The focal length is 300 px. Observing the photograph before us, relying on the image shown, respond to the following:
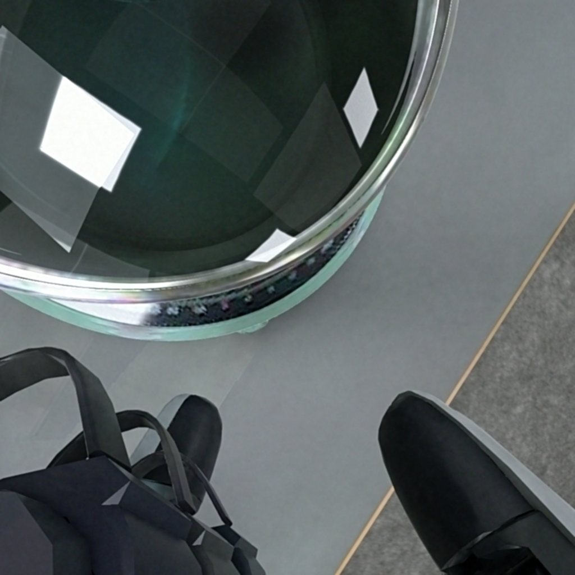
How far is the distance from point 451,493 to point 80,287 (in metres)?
0.103

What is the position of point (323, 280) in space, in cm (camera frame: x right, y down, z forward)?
(2.4, -0.5, 19.6)

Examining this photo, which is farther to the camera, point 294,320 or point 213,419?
point 294,320

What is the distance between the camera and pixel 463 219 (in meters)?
0.298

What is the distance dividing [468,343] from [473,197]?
0.155 metres

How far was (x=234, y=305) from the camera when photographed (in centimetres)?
18.0

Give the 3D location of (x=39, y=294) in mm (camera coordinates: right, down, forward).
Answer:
(-63, 2, 75)

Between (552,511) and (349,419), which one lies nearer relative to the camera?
(552,511)

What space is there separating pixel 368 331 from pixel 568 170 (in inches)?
11.22

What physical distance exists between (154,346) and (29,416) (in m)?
0.101

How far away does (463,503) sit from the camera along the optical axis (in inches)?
2.60

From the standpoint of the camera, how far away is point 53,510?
0.017 m

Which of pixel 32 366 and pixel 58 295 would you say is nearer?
pixel 32 366

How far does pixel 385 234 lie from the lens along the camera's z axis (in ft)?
0.910

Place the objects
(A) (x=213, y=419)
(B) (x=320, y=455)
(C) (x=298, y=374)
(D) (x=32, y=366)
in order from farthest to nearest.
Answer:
(B) (x=320, y=455) > (C) (x=298, y=374) > (A) (x=213, y=419) > (D) (x=32, y=366)

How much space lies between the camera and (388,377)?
0.307 metres

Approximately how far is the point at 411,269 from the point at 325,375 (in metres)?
0.133

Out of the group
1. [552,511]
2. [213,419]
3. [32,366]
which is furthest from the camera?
[213,419]

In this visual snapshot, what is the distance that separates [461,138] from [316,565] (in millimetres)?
465

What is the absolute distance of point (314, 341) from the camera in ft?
0.908

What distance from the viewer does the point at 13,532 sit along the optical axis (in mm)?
14

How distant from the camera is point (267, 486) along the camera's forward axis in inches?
11.44

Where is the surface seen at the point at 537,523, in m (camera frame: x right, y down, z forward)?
(0.051, 0.048, 0.061)
